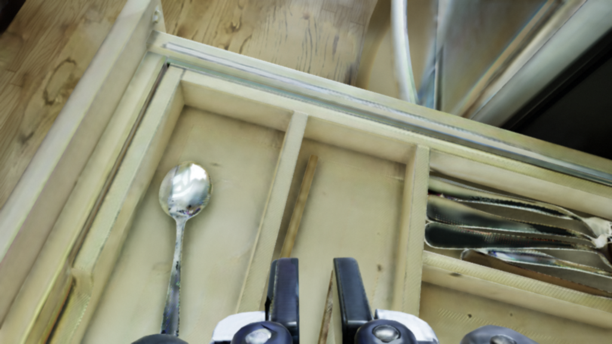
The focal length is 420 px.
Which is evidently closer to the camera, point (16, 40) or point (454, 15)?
point (454, 15)

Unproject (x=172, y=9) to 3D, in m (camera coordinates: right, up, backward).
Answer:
(-0.453, 0.552, -1.408)

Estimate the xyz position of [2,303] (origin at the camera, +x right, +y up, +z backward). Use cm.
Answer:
(-15.8, -6.8, -21.6)

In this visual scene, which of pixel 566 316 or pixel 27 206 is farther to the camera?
pixel 566 316

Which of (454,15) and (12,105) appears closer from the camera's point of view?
(454,15)

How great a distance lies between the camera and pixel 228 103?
0.318m

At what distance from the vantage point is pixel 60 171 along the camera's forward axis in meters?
0.237

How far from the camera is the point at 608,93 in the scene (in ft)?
1.229

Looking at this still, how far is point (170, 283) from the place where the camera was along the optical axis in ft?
0.867

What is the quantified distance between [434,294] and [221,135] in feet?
0.649

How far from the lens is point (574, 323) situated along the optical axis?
11.97 inches

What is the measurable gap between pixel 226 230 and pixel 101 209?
8.1cm

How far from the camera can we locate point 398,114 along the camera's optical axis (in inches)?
12.72

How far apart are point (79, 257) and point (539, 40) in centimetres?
37.4

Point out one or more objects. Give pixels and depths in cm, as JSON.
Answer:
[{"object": "silver spoon", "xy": [196, 184], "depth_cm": 29.3}, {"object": "brown wooden chopstick", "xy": [288, 239], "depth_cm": 28.9}, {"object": "silver utensil", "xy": [535, 258], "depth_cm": 31.7}]

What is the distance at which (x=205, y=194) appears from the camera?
291mm

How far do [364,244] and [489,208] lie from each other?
112 mm

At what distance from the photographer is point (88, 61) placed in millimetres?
1258
